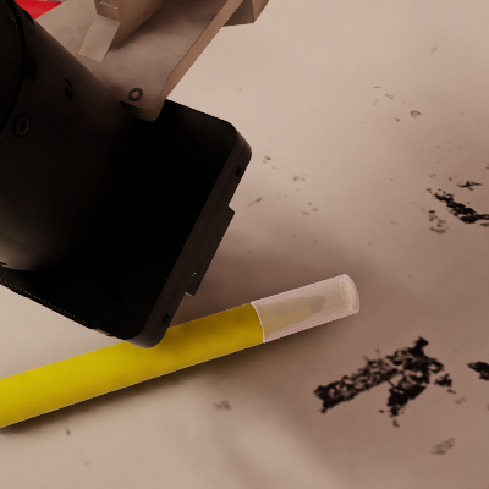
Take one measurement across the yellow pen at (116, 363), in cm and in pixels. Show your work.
True span ≈ 1.5 cm
Opposite edges: (111, 346), (124, 387)
Span in pixels = √((124 − 111)² + (387 − 346)²) = 43 px
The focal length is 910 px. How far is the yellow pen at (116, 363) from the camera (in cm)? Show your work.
Distance = focal length × true span ÷ span in pixels = 910 × 1.5 ÷ 43 = 31.7 cm
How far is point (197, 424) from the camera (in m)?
0.301
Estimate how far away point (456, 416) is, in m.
0.301
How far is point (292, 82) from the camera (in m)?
0.432
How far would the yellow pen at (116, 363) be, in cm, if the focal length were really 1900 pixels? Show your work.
Distance = focal length × true span ÷ span in pixels = 1900 × 1.5 ÷ 43 = 66.3 cm
